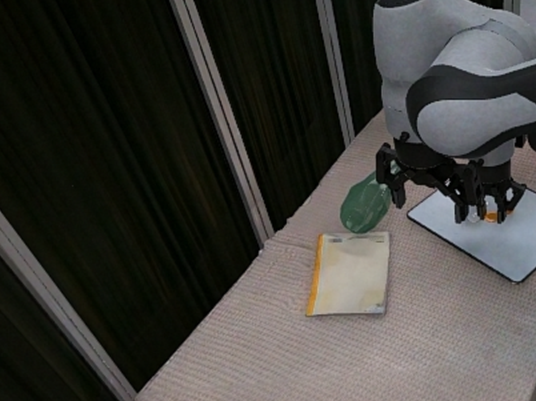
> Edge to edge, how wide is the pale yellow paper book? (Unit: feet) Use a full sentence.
The span of the pale yellow paper book from edge to edge is 0.5 feet.
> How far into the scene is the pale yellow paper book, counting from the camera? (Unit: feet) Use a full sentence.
The camera is separated from the pale yellow paper book by 4.0 feet.
